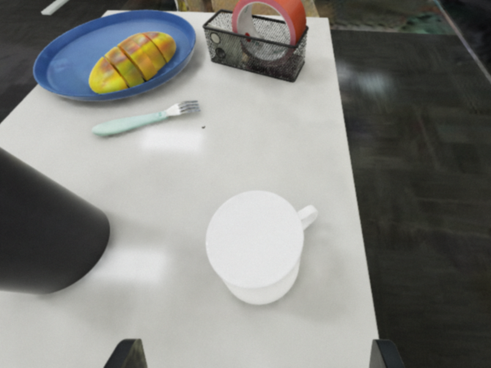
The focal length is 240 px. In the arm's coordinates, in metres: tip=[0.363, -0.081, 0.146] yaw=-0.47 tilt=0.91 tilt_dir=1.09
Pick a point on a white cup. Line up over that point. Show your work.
White cup: at (243, 240)
Where the gripper would land: (266, 323)
Offset right in the image ≈ -0.015 m
Offset up in the image ≈ 0.044 m
Image right, in the arm's axes = (cos(yaw), sin(yaw)) = (cos(-0.47), sin(-0.47)) = (0.892, -0.453)
Image up, in the arm's axes = (-sin(yaw), cos(yaw)) = (0.453, 0.892)
Move = offset right × image right + offset up × image up = -0.015 × (0.892, -0.453) + 0.044 × (0.453, 0.892) = (0.007, 0.046) m
New position = tip + move = (0.363, -0.081) + (0.007, 0.046) = (0.370, -0.035) m
Distance to move = √(0.007² + 0.046²) = 0.047 m
Lined up to begin with (within 0.02 m)? 0.047 ≥ 0.02, so no
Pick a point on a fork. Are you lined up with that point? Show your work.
Fork: at (149, 119)
Where the gripper would land: (266, 323)
Offset right in the image ≈ -0.161 m
Offset up in the image ≈ 0.222 m
Image right, in the arm's axes = (cos(yaw), sin(yaw)) = (cos(-0.47), sin(-0.47)) = (0.892, -0.453)
Image up, in the arm's axes = (-sin(yaw), cos(yaw)) = (0.453, 0.892)
Move = offset right × image right + offset up × image up = -0.161 × (0.892, -0.453) + 0.222 × (0.453, 0.892) = (-0.043, 0.271) m
New position = tip + move = (0.363, -0.081) + (-0.043, 0.271) = (0.320, 0.190) m
Distance to move = √((-0.043)² + 0.271²) = 0.274 m
Lined up (within 0.02 m)? 0.274 ≥ 0.02, so no
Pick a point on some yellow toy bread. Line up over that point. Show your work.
Yellow toy bread: at (123, 64)
Where the gripper would land: (266, 323)
Offset right in the image ≈ -0.208 m
Offset up in the image ≈ 0.299 m
Image right, in the arm's axes = (cos(yaw), sin(yaw)) = (cos(-0.47), sin(-0.47)) = (0.892, -0.453)
Image up, in the arm's axes = (-sin(yaw), cos(yaw)) = (0.453, 0.892)
Move = offset right × image right + offset up × image up = -0.208 × (0.892, -0.453) + 0.299 × (0.453, 0.892) = (-0.050, 0.361) m
New position = tip + move = (0.363, -0.081) + (-0.050, 0.361) = (0.313, 0.280) m
Distance to move = √((-0.050)² + 0.361²) = 0.364 m
Lined up to begin with (within 0.02 m)? 0.364 ≥ 0.02, so no
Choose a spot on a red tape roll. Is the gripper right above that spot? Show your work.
Red tape roll: at (294, 9)
Where the gripper would land: (266, 323)
Offset right in the image ≈ 0.031 m
Offset up in the image ≈ 0.339 m
Image right, in the arm's axes = (cos(yaw), sin(yaw)) = (cos(-0.47), sin(-0.47)) = (0.892, -0.453)
Image up, in the arm's axes = (-sin(yaw), cos(yaw)) = (0.453, 0.892)
Move = offset right × image right + offset up × image up = 0.031 × (0.892, -0.453) + 0.339 × (0.453, 0.892) = (0.181, 0.288) m
New position = tip + move = (0.363, -0.081) + (0.181, 0.288) = (0.544, 0.207) m
Distance to move = √(0.181² + 0.288²) = 0.340 m
Lined up (within 0.02 m)? 0.340 ≥ 0.02, so no
